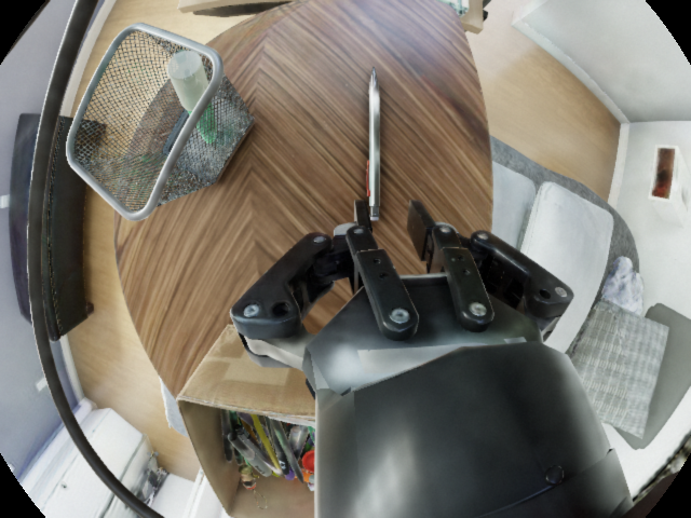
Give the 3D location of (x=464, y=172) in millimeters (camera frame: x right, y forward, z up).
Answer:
(106, 218, 77)

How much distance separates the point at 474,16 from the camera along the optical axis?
334mm

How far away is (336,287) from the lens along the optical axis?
0.242 m

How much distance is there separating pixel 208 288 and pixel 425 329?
0.223m

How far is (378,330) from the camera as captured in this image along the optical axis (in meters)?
0.080

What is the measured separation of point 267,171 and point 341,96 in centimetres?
8.9

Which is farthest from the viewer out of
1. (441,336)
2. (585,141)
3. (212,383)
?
(585,141)

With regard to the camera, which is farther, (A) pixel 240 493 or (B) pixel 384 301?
(A) pixel 240 493

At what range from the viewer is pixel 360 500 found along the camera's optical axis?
3.2cm

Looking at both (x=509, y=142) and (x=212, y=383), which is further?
(x=509, y=142)

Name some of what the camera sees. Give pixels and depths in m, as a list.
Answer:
- mesh basket (179,140): 0.104 m
- propelling pencil (373,91): 0.191 m

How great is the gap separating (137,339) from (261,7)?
1798 mm

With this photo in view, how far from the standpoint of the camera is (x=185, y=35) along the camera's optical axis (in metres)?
0.873

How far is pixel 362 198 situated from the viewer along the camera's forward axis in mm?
222

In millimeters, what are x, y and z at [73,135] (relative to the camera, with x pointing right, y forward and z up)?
(-174, 99, 79)

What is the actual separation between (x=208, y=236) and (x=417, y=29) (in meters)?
0.272

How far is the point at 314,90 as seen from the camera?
0.197 m

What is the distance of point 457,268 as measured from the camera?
95mm
